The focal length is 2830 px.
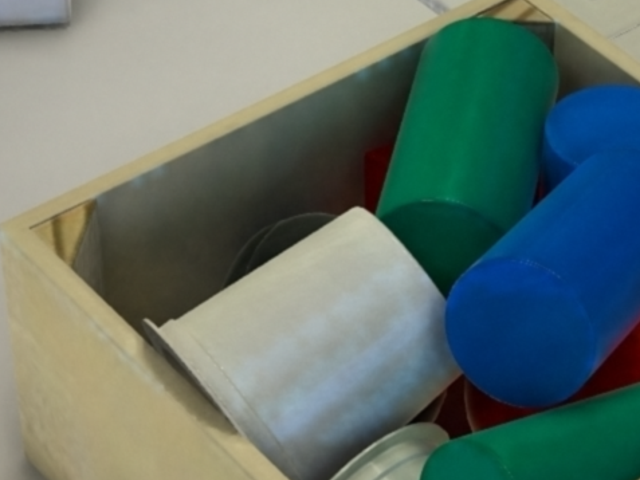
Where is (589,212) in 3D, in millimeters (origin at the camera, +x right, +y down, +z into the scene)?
(49, -5, 516)

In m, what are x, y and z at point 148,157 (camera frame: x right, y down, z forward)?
(-0.034, -0.016, 0.557)

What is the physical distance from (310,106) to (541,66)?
48mm

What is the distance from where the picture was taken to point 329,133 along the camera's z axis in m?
0.58

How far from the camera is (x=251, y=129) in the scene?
0.57 metres

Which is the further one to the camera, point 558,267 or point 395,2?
point 395,2

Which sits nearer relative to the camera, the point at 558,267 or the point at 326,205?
the point at 558,267

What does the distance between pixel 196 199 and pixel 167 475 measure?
68 mm

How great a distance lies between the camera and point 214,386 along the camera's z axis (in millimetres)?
503

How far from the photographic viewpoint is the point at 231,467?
0.50m

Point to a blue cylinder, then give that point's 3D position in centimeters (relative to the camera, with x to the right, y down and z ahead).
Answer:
[560,279], at (4.2, 0.7, 49.4)

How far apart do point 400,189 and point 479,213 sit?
0.056 feet

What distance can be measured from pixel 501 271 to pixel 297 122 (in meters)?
0.09

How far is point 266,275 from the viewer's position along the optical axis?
518 mm

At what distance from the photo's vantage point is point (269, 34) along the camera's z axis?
692 millimetres

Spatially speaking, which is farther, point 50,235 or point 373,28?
point 373,28

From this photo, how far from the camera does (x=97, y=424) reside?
1.779ft

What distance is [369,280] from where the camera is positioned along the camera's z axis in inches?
20.09
